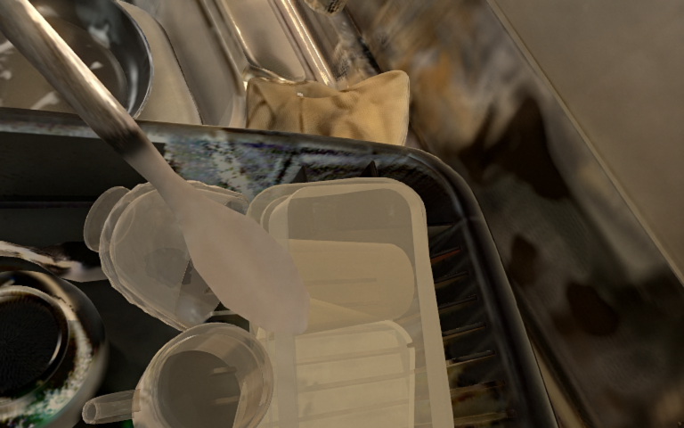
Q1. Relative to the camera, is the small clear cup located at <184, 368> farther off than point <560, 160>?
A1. Nope

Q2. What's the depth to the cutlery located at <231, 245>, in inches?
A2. It's 5.7 inches away.

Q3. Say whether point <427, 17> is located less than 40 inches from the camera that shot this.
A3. Yep

